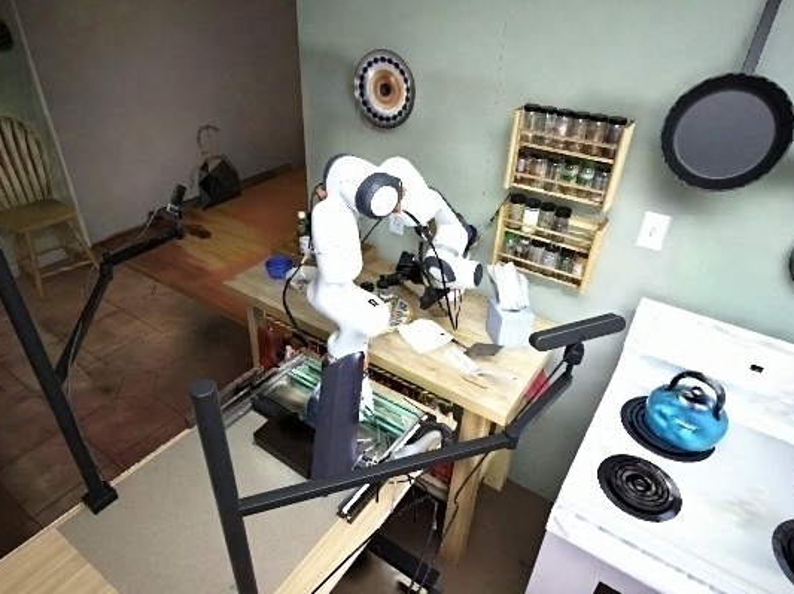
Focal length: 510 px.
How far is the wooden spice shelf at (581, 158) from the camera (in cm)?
145.5
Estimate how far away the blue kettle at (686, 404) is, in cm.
132.3
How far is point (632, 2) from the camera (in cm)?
131.1
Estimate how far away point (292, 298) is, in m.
1.923
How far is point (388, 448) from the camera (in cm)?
139.1
